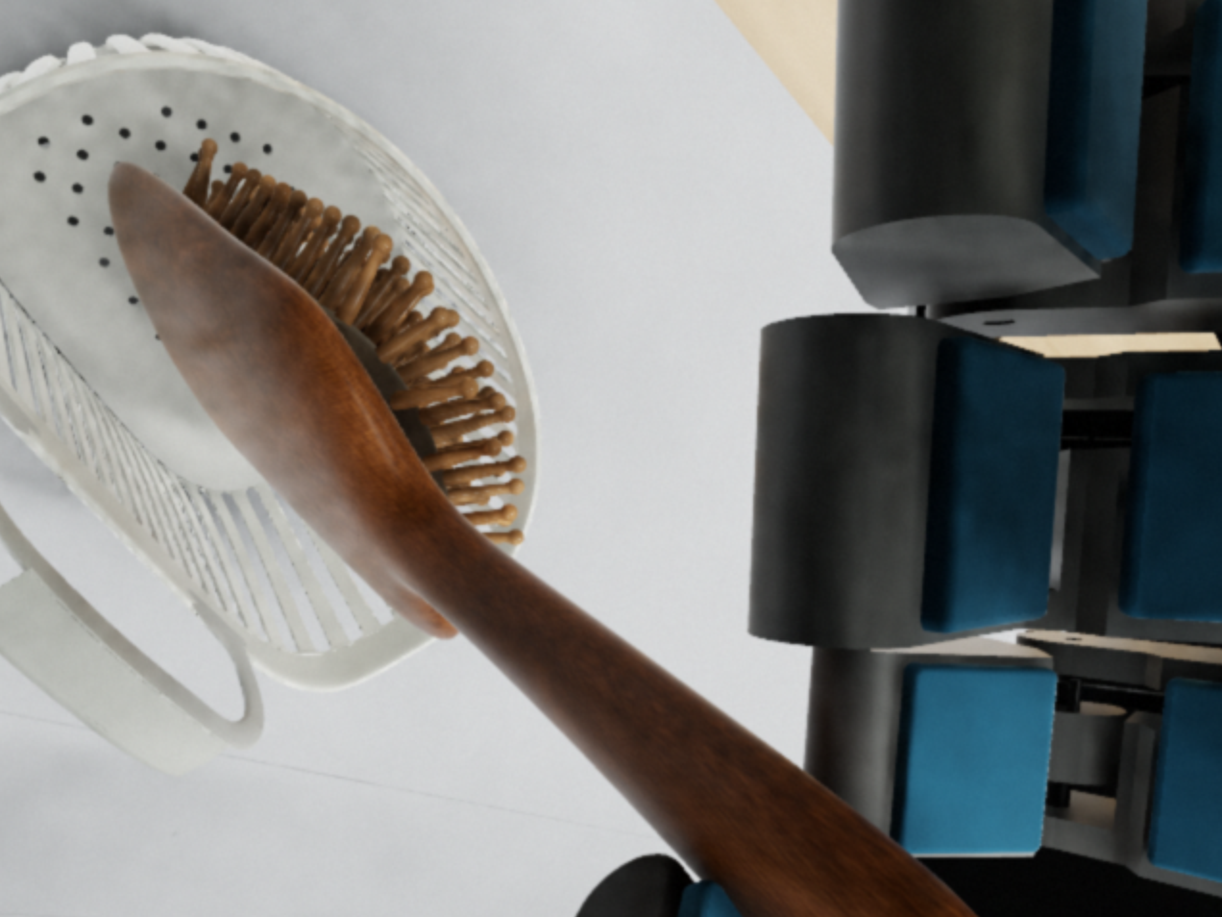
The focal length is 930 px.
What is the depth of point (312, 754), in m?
0.369
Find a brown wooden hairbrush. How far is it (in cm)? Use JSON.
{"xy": [300, 418], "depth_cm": 15.2}
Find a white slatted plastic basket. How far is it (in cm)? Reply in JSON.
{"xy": [37, 256], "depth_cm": 22.6}
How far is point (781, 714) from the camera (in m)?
0.505
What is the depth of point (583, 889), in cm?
51.8
